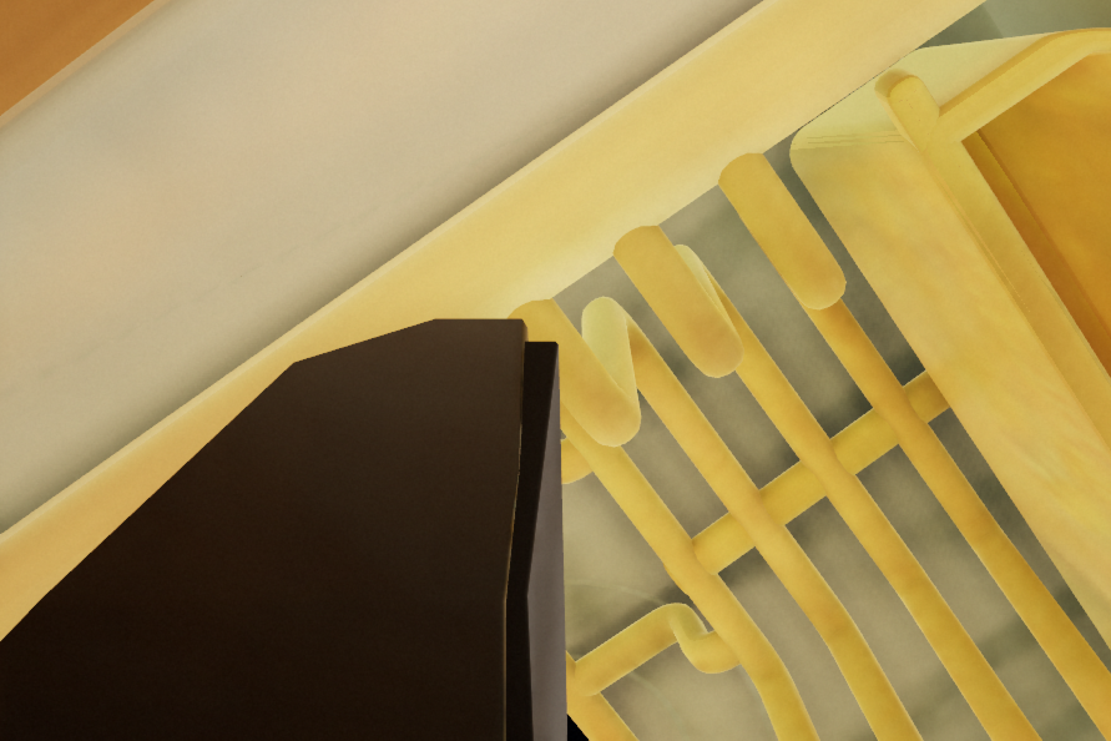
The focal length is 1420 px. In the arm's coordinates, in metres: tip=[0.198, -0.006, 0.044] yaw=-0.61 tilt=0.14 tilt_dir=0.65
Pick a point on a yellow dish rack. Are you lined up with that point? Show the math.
Yellow dish rack: at (1067, 197)
Spot straight below the gripper: (715, 228)
Error right in the image ~ 0.028 m
Error up in the image ~ 0.009 m
Image right, in the arm's axes = (cos(yaw), sin(yaw)) = (cos(-0.61), sin(-0.61)) = (0.820, -0.573)
Image up, in the arm's axes = (-sin(yaw), cos(yaw)) = (0.573, 0.820)
Move = error right * image right + error up * image up = 0.028 * (0.820, -0.573) + 0.009 * (0.573, 0.820) = (0.028, -0.009) m
Goal = tip + move = (0.198, -0.006) + (0.028, -0.009) = (0.226, -0.015) m
Distance to move = sqrt(0.028**2 + (-0.009)**2) = 0.029 m
Lined up (within 0.02 m)? 0.029 >= 0.02, so no
